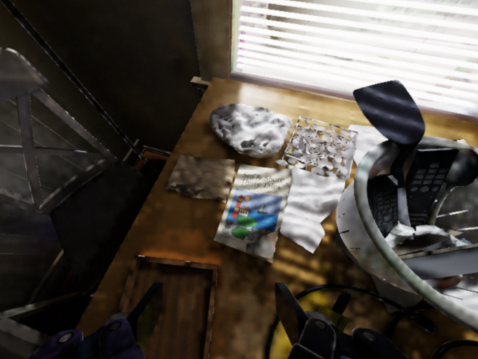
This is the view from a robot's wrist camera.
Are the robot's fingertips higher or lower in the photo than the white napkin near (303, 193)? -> lower
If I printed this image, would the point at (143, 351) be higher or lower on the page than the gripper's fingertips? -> lower
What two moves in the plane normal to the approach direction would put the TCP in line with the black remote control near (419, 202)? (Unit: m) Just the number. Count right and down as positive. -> [+0.352, -0.060]
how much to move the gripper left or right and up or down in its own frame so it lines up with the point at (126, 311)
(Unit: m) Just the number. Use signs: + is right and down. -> [-0.176, +0.141]
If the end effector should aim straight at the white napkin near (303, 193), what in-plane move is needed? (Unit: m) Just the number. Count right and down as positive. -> [+0.198, -0.076]
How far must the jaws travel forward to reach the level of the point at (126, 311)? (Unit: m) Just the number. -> 0.171
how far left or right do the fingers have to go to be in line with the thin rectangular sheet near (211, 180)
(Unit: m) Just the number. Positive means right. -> -0.024
